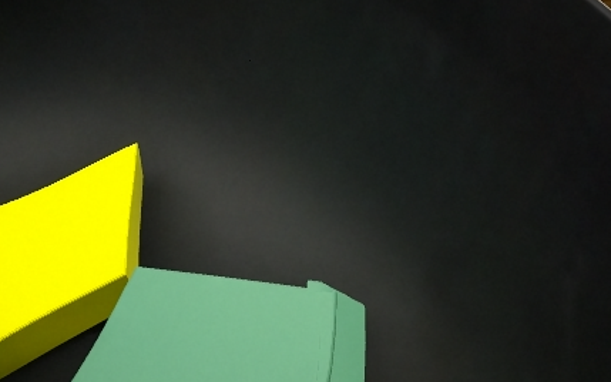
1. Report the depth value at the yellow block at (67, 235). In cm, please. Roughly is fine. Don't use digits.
twelve centimetres
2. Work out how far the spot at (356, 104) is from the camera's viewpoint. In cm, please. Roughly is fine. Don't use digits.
thirteen centimetres
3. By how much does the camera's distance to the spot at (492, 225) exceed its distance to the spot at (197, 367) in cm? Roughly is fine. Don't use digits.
three centimetres
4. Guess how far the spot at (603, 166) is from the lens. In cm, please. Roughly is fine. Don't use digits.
ten centimetres
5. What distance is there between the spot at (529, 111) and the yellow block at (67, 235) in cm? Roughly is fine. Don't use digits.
seven centimetres
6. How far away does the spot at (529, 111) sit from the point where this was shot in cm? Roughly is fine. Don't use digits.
eleven centimetres
